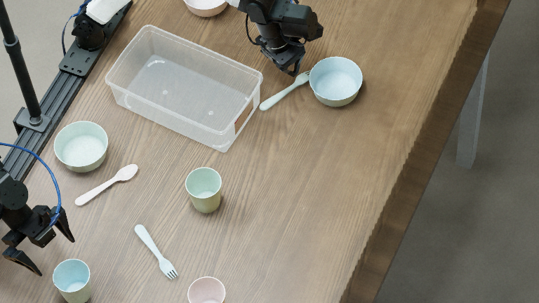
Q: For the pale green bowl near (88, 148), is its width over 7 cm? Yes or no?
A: Yes.
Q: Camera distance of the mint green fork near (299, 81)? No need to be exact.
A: 317 cm.
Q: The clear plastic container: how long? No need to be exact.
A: 33 cm.
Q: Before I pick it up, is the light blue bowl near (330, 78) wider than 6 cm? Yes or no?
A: Yes.
